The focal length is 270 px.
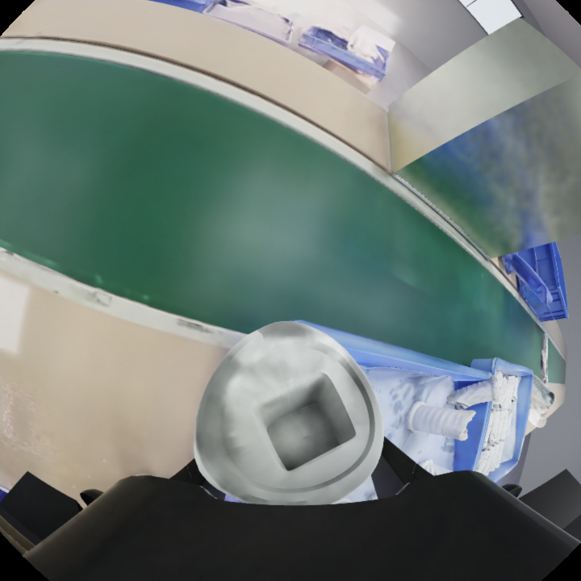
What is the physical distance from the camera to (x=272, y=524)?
0.59 inches

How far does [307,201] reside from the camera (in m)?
0.44

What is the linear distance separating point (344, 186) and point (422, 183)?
0.779ft

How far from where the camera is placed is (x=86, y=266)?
267 mm

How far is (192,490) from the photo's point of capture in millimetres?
19

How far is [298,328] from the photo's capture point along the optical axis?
86mm

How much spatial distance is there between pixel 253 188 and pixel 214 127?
135 mm

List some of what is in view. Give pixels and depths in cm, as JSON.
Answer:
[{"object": "panel", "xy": [528, 131], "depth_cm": 30.2}]

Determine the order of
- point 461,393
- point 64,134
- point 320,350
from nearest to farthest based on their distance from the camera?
1. point 320,350
2. point 64,134
3. point 461,393

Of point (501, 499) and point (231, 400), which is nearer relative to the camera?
point (501, 499)

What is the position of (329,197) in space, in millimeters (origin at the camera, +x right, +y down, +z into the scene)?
(73, -173, 470)

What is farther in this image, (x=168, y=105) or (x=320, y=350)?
(x=168, y=105)

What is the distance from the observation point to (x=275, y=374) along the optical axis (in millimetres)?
81

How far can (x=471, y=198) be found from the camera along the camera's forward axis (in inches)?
21.91

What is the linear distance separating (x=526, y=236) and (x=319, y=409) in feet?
3.08

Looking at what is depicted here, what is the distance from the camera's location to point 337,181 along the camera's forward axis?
1.601 ft

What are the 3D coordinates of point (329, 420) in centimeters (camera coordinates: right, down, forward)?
(1.7, 5.6, 10.4)

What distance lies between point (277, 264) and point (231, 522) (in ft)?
1.27
